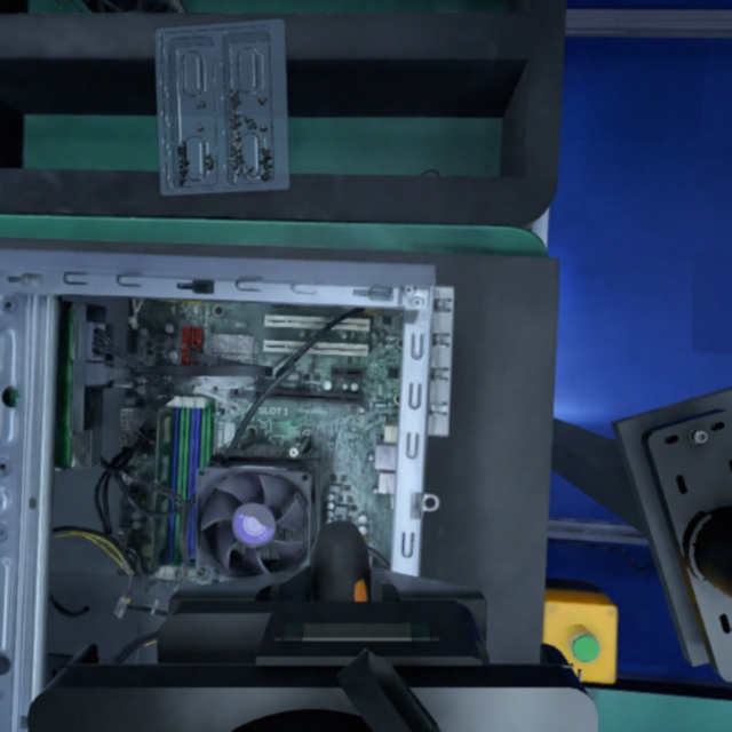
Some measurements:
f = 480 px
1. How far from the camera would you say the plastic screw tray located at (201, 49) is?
42.3 cm.
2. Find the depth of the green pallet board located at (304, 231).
42.4 cm.
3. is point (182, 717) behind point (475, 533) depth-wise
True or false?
False.
